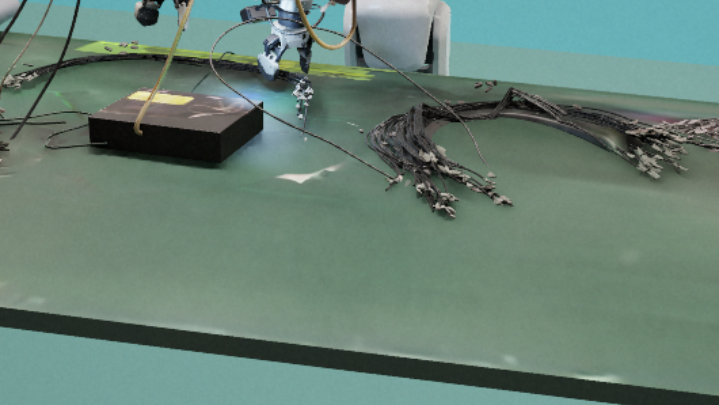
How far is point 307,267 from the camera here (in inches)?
59.54

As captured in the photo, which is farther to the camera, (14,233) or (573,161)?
(573,161)

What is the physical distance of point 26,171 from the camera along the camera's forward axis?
1812 mm

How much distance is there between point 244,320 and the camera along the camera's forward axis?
136.8 cm

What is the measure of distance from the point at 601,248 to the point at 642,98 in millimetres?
816

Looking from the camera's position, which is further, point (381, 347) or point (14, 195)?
point (14, 195)

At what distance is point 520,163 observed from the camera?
75.69 inches

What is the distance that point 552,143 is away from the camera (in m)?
2.031

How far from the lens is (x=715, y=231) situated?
1.663 metres

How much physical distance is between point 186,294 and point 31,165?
0.546m

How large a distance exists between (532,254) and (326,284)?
314 mm

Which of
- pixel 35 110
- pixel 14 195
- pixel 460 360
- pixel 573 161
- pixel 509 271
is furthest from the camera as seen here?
pixel 35 110

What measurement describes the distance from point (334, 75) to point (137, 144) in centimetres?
62.3

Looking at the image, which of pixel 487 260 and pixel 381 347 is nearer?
pixel 381 347

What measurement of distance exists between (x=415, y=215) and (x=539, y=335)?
402 millimetres

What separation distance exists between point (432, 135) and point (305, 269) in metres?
0.626

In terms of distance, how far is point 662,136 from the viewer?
1.982 m

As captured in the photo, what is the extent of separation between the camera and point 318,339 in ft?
4.353

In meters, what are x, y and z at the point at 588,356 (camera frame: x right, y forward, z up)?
(0.276, 1.295, -0.186)

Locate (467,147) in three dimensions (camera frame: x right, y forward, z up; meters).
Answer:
(0.199, 1.995, 0.101)

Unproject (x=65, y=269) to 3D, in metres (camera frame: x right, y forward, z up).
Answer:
(-0.386, 1.488, -0.089)

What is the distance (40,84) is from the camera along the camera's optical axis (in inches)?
89.45

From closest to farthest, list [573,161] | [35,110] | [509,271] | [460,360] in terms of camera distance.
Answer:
[460,360]
[509,271]
[573,161]
[35,110]
